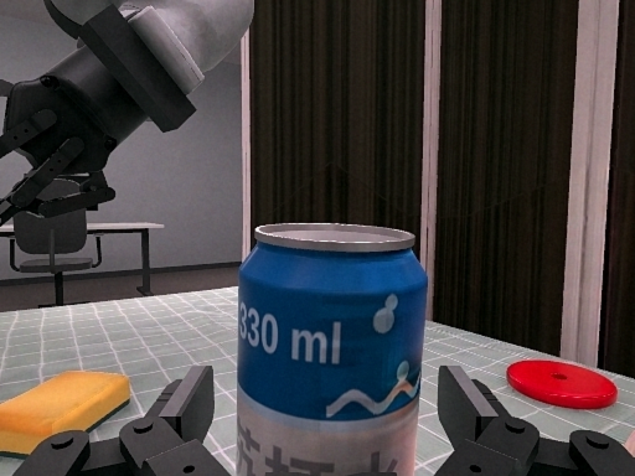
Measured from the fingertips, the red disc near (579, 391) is 34.7 centimetres away.
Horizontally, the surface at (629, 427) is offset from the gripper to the right.
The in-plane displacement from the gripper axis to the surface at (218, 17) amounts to 9.6 centimetres to the left and 23.0 centimetres up.
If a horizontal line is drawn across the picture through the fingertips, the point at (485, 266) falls above it.
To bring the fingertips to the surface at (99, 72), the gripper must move 17.5 centimetres to the left, 16.3 centimetres up and 19.0 centimetres forward.
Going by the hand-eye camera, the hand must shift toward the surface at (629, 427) down.
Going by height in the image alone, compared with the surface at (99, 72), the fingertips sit lower.
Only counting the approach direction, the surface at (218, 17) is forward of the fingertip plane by 26.3 centimetres.
